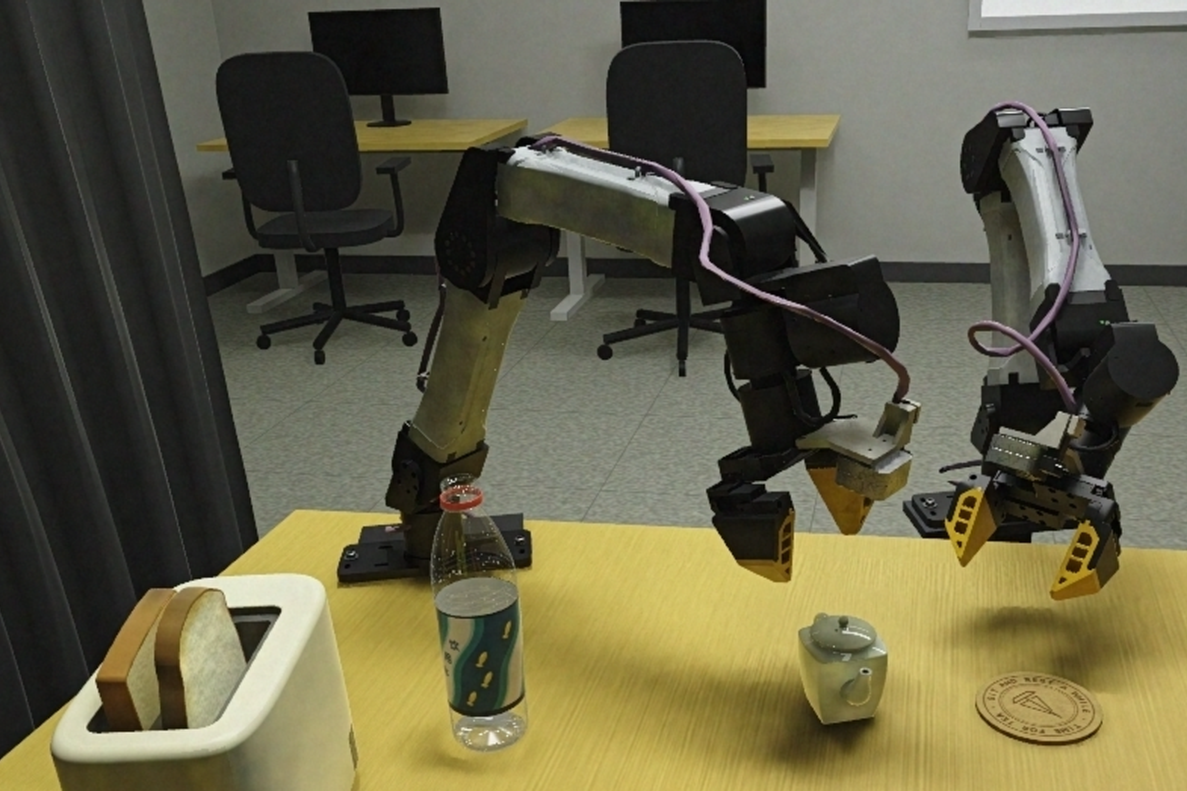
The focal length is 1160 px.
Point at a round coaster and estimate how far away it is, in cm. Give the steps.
Location: (1042, 705)
Edge pixels: (977, 708), (1101, 708)
Apparent span = 1101 − 977 = 124 px
True span ≈ 9.7 cm
Distance = focal length × true span / apparent span = 1160 × 9.7 / 124 = 90.7 cm
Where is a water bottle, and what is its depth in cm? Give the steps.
Location: (495, 679)
Edge pixels: (459, 473), (496, 751)
Apparent span = √((496 − 459)² + (751 − 473)²) = 280 px
True span ≈ 22.1 cm
Distance = focal length × true span / apparent span = 1160 × 22.1 / 280 = 91.6 cm
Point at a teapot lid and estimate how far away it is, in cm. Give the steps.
Location: (846, 626)
Edge pixels: (808, 633), (877, 633)
Apparent span = 877 − 808 = 69 px
True span ≈ 5.3 cm
Distance = focal length × true span / apparent span = 1160 × 5.3 / 69 = 89.1 cm
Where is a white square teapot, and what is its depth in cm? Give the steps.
Location: (847, 690)
Edge pixels: (801, 675), (886, 675)
Apparent span = 886 − 801 = 85 px
True span ≈ 6.7 cm
Distance = focal length × true span / apparent span = 1160 × 6.7 / 85 = 91.4 cm
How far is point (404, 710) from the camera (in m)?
0.98
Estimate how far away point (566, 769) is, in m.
0.90
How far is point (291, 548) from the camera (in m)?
1.28
